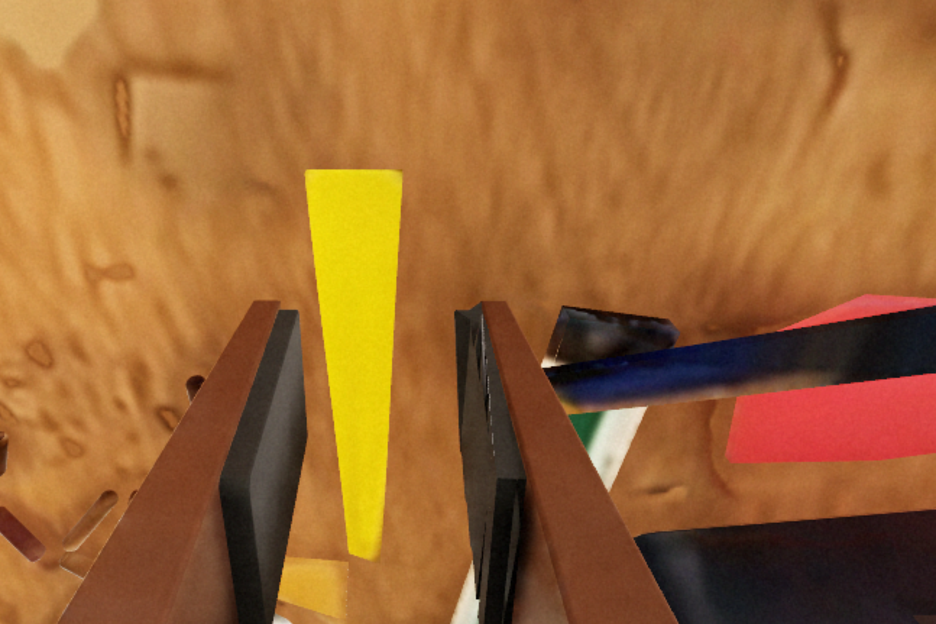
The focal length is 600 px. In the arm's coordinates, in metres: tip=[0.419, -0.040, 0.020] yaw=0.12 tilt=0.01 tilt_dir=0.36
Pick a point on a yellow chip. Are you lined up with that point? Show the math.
Yellow chip: at (314, 587)
Going straight down, the gripper lands at: (380, 348)
Offset right in the picture ≈ -0.015 m
Offset up in the picture ≈ -0.060 m
Picture right, in the arm's axes = (cos(yaw), sin(yaw)) = (cos(0.12), sin(0.12)) = (0.993, 0.120)
Picture up, in the arm's axes = (-sin(yaw), cos(yaw)) = (-0.120, 0.993)
Move = offset right × picture right + offset up × picture up = -0.015 × (0.993, 0.120) + (-0.060) × (-0.120, 0.993) = (-0.008, -0.061) m
Target = tip + move = (0.419, -0.040) + (-0.008, -0.061) = (0.411, -0.101) m
Distance to move = √((-0.008)² + (-0.061)²) = 0.062 m
Lined up (within 0.02 m)? 0.062 ≥ 0.02, so no
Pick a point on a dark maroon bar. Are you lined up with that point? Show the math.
Dark maroon bar: at (15, 530)
Going straight down, the gripper lands at: (380, 348)
Offset right in the picture ≈ -0.075 m
Offset up in the picture ≈ -0.042 m
Picture right, in the arm's axes = (cos(yaw), sin(yaw)) = (cos(0.12), sin(0.12)) = (0.993, 0.120)
Picture up, in the arm's axes = (-sin(yaw), cos(yaw)) = (-0.120, 0.993)
Move = offset right × picture right + offset up × picture up = -0.075 × (0.993, 0.120) + (-0.042) × (-0.120, 0.993) = (-0.069, -0.051) m
Target = tip + move = (0.419, -0.040) + (-0.069, -0.051) = (0.350, -0.091) m
Distance to move = √((-0.069)² + (-0.051)²) = 0.086 m
Lined up (within 0.02 m)? 0.086 ≥ 0.02, so no
